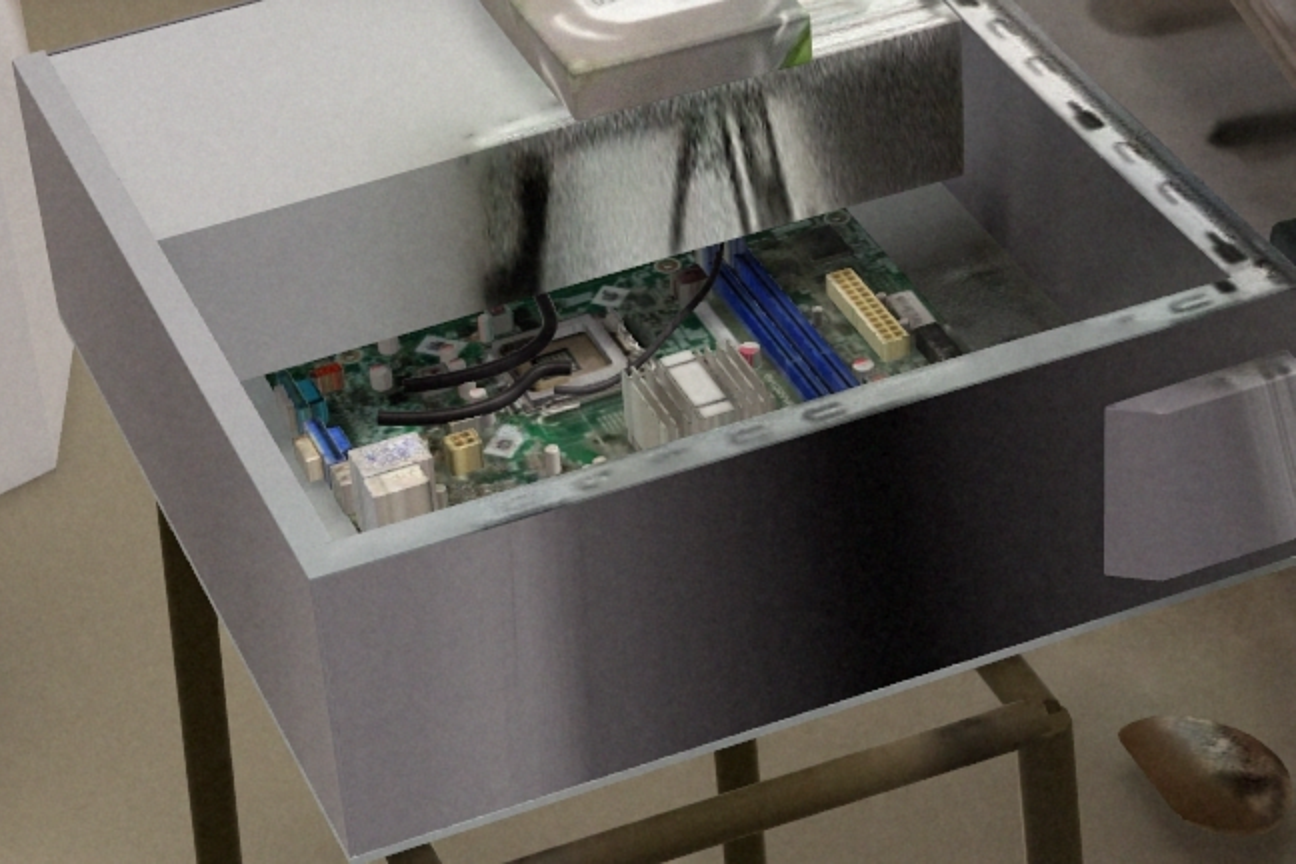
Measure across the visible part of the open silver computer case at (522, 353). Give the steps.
Real span ≈ 37.6 cm
Opposite edges: (142, 475), (1167, 147)
Span in pixels = sqrt((1167 - 142)^2 + (475 - 147)^2) = 1076 px
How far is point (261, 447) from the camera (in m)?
1.233
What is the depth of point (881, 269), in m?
1.488
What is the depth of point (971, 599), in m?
1.282
